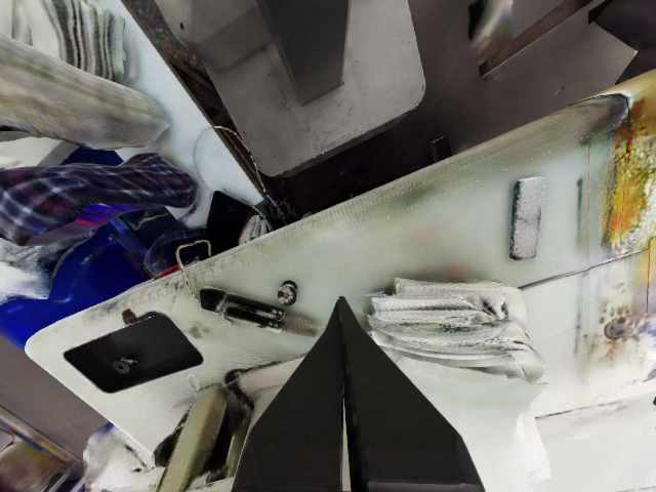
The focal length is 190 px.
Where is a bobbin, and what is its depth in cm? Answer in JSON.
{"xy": [284, 297], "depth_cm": 15.2}
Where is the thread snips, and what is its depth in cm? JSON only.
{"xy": [290, 323], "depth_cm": 16.5}
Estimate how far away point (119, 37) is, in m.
0.286
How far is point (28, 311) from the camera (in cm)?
59.9
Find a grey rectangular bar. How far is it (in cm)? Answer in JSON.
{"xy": [521, 236], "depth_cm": 13.4}
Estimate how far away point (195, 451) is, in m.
0.159
